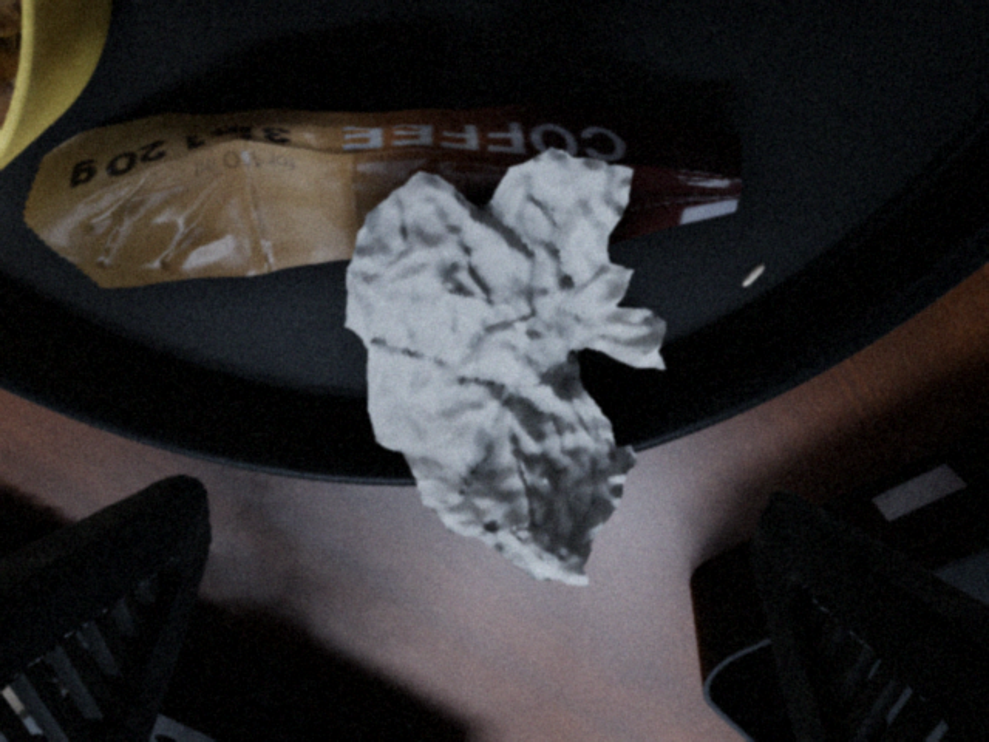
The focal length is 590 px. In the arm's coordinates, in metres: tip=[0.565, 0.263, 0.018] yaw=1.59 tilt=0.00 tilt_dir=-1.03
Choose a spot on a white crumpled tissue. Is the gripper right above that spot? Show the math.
White crumpled tissue: at (433, 303)
Spot straight below the gripper: (488, 361)
Gap right in the image ≈ -0.013 m
Gap up in the image ≈ 0.015 m
Image right, in the arm's axes = (cos(yaw), sin(yaw)) = (cos(1.59), sin(1.59)) = (-0.019, 1.000)
Image up, in the arm's axes = (-sin(yaw), cos(yaw)) = (-1.000, -0.019)
Move = gap right × image right + gap up × image up = -0.013 × (-0.019, 1.000) + 0.015 × (-1.000, -0.019) = (-0.015, -0.013) m
Target = tip + move = (0.565, 0.263) + (-0.015, -0.013) = (0.550, 0.250) m
Distance to move = √((-0.015)² + (-0.013)²) = 0.01985 m
Lined up (within 0.02 m)? 0.01985 < 0.02, so yes
